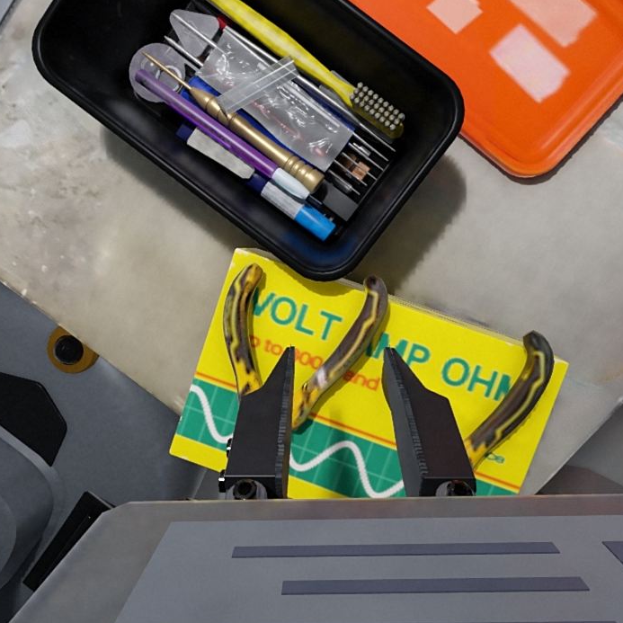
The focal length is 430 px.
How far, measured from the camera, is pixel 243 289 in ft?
0.701

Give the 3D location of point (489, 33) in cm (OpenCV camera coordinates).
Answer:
(10.5, -16.4, 23.4)

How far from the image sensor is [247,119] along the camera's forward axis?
237 millimetres

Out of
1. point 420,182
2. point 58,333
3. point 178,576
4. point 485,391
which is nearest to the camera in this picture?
point 178,576

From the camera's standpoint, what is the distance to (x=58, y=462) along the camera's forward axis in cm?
62.5

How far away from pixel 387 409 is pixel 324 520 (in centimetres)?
20.9

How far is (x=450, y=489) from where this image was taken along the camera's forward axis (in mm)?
95

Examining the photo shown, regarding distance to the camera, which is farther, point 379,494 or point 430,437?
point 379,494

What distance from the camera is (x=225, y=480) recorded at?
0.104 meters

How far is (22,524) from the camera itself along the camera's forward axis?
574 millimetres

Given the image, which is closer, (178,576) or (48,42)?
(178,576)

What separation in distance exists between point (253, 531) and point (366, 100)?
8.98 inches

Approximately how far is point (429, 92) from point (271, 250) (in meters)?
0.109

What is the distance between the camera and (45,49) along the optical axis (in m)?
0.200

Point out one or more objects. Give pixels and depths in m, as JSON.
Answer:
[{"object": "yellow brush", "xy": [276, 36], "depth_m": 0.223}, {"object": "gold precision screwdriver", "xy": [279, 159], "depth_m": 0.229}, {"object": "yellow black pliers", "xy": [350, 347], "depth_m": 0.212}, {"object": "small clear plastic tube", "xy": [255, 83], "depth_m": 0.206}]

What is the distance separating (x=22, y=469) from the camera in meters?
0.601

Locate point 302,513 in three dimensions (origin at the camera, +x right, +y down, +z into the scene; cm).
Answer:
(-0.1, 1.3, 2.9)

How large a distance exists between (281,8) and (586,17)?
17.6 centimetres
